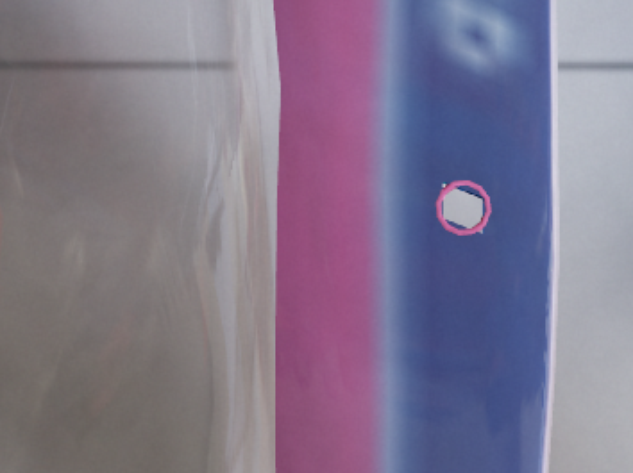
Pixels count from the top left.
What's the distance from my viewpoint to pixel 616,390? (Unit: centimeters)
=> 43.6
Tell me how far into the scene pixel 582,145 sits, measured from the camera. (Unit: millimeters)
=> 379
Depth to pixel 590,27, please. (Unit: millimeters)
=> 354
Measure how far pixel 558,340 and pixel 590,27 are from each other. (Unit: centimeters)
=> 16.5
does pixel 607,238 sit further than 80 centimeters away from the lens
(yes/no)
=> No
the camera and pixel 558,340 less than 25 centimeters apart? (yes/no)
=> No
